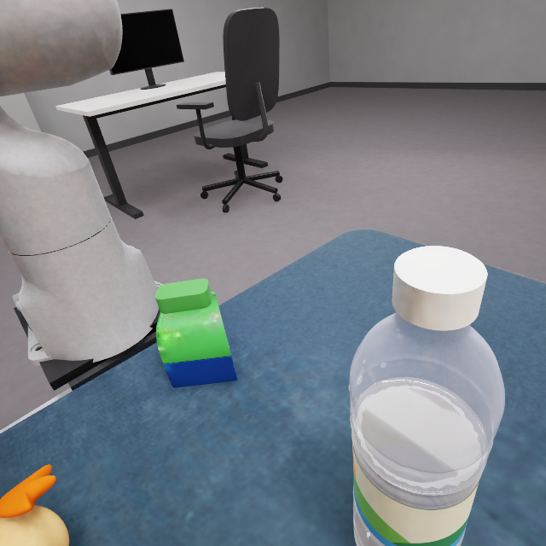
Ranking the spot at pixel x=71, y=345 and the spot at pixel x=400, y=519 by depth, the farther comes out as the spot at pixel x=71, y=345.
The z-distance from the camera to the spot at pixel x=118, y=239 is 43.8 centimeters.
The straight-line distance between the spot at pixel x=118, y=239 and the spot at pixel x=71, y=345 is 13.4 centimeters.
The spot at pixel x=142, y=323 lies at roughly 46.2 centimeters from the camera.
